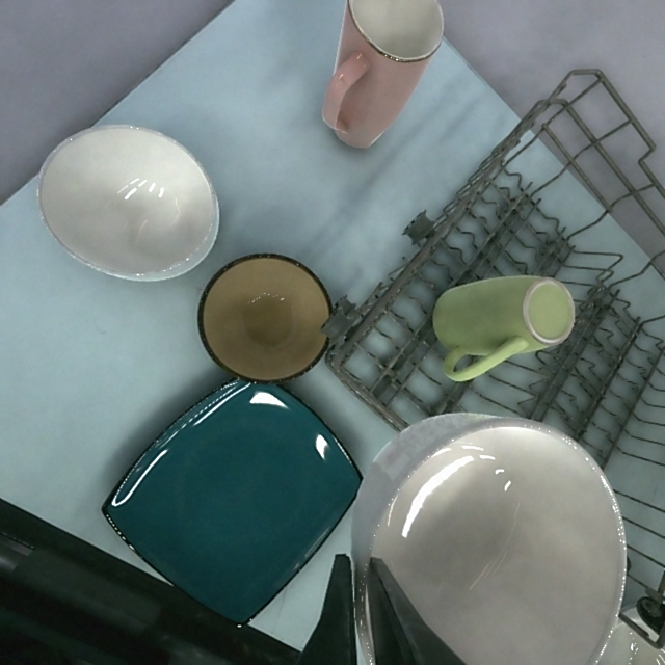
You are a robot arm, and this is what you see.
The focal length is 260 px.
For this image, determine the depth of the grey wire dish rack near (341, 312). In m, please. Its depth is about 0.204 meters.
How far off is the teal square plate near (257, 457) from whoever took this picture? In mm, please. 264 millimeters or so.
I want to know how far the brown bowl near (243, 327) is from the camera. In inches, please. Close to 10.4 inches.
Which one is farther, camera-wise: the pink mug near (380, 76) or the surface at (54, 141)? Looks like the surface at (54, 141).
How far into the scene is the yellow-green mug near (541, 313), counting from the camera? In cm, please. Roughly 22.2 centimeters.
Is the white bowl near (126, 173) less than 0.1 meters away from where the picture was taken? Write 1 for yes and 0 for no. 0
